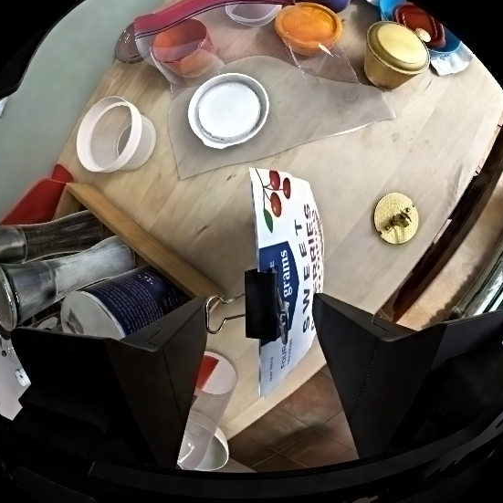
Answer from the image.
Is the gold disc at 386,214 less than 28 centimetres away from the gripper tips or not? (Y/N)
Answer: Y
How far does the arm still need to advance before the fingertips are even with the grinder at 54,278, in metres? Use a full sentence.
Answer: Along the tool axis, the grinder at 54,278 sits beyond the tool tip by 0.087 metres.
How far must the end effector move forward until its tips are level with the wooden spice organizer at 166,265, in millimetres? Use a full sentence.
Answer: Looking down the gripper's axis, the fingertips are behind the wooden spice organizer at 166,265 by 166 millimetres.
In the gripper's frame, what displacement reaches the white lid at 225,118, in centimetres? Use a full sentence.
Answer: The fingertips will meet the white lid at 225,118 after a gripper-frame move of 2.7 centimetres left, 12.7 centimetres up and 19.9 centimetres forward.
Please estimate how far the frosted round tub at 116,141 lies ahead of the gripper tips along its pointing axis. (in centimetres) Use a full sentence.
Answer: Projected onto the approach axis, the distance from the fingertips to the frosted round tub at 116,141 comes to 24.9 centimetres.
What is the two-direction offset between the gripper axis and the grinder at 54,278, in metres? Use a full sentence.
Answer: The alignment correction needed for the grinder at 54,278 in the tool frame is 0.192 metres left and 0.027 metres down.
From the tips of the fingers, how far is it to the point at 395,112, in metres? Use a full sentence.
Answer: From the end effector fingertips to the point at 395,112 it is 0.288 metres.
